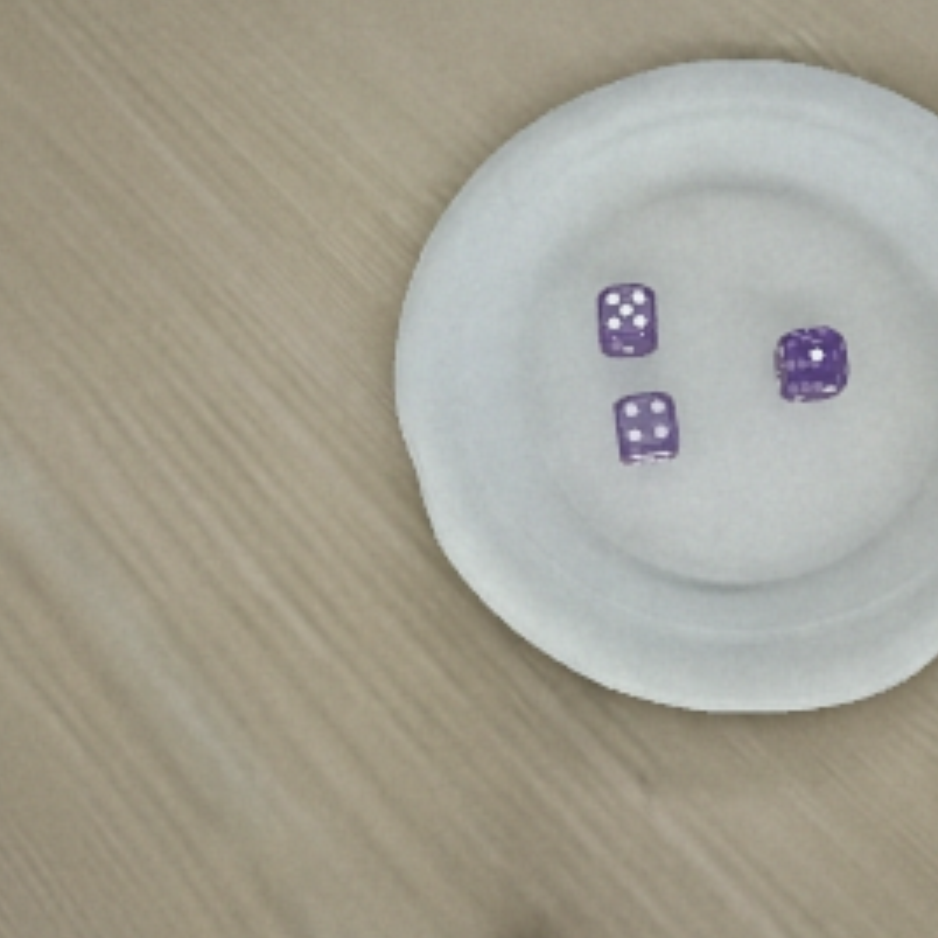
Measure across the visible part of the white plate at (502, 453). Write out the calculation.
Physical size ≈ 15.5 cm
Edges: (743, 60), (743, 710)
Size in pixels = 710 − 60 = 650 px
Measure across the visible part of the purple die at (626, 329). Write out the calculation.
Physical size ≈ 1.7 cm
Edges: (626, 284), (626, 356)
Size in pixels = 356 − 284 = 72 px
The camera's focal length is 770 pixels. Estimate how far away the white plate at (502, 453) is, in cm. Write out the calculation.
Depth = focal length × physical size / size in pixels = 770 × 15.5 / 650 = 18.4 cm
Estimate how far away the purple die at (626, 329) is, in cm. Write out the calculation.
Depth = focal length × physical size / size in pixels = 770 × 1.7 / 72 = 18.2 cm
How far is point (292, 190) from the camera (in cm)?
21.0
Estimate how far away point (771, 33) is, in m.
0.210
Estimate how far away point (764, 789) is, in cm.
17.0
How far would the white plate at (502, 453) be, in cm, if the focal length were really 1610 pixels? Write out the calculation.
Depth = focal length × physical size / size in pixels = 1610 × 15.5 / 650 = 38.4 cm
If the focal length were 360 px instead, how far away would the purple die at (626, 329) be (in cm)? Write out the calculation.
Depth = focal length × physical size / size in pixels = 360 × 1.7 / 72 = 8.5 cm
